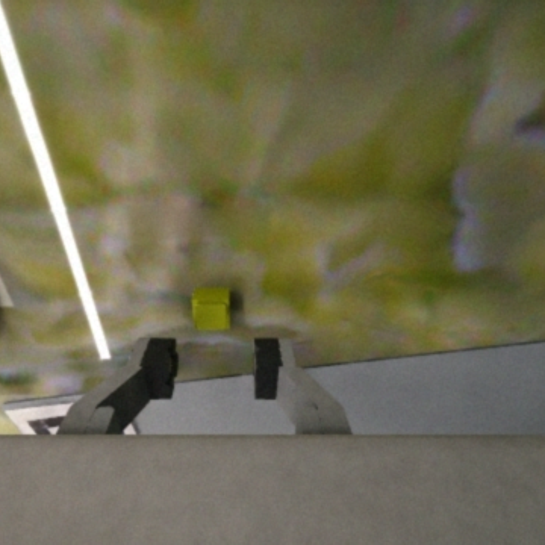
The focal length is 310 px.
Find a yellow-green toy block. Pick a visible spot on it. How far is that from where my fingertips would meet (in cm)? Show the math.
Where the fingertips would meet: pixel (215, 348), depth ≈ 12.9 cm
Yellow-green toy block: pixel (212, 298), depth ≈ 12.9 cm
Forward = object depth − fingertip depth = 12.9 − 12.9 = 0.0 cm
Right of the fingertips ≈ -0.1 cm
Down from the fingertips ≈ -2.0 cm
Total distance = √(forward² + right² + down²) = √(0.0² + (-0.1)² + (-2.0)²) = 2.0 cm
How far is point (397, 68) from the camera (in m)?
0.097
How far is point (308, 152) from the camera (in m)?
0.109
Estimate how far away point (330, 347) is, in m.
0.155
